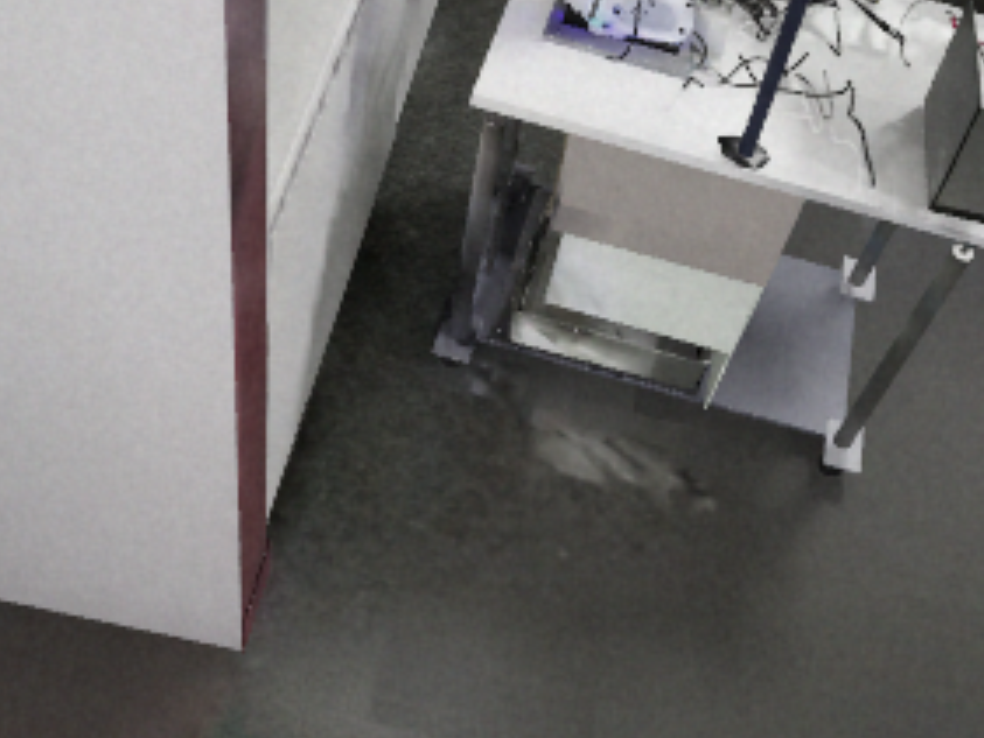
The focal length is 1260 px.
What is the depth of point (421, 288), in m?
2.718
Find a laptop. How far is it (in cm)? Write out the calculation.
Location: (954, 145)
Endpoints: (953, 32), (973, 220)
Apparent size = sqrt((973 - 953)^2 + (220 - 32)^2) = 189 px
Real size ≈ 31.6 cm
Distance from the camera = focal length * real size / apparent size = 1260 * 31.6 / 189 = 210.7 cm
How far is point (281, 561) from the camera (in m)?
2.271
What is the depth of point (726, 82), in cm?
209.0
